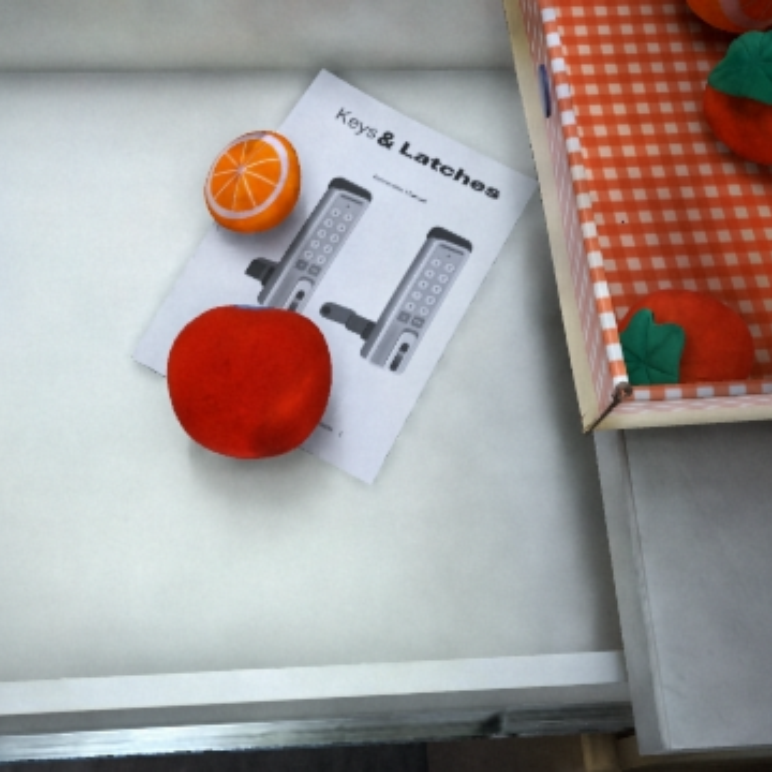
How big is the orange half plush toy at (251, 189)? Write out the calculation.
Real size: about 5.6 cm
Endpoints: (251, 132), (251, 233)
Size in the image = 233 - 132 = 101 px
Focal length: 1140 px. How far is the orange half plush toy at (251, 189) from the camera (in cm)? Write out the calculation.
Distance = focal length * real size / size in the image = 1140 * 5.6 / 101 = 63.2 cm
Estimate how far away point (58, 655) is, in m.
0.553
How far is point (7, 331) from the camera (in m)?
0.614
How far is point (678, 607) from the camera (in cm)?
41.9
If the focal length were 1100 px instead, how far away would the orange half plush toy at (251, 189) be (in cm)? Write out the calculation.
Distance = focal length * real size / size in the image = 1100 * 5.6 / 101 = 61.0 cm
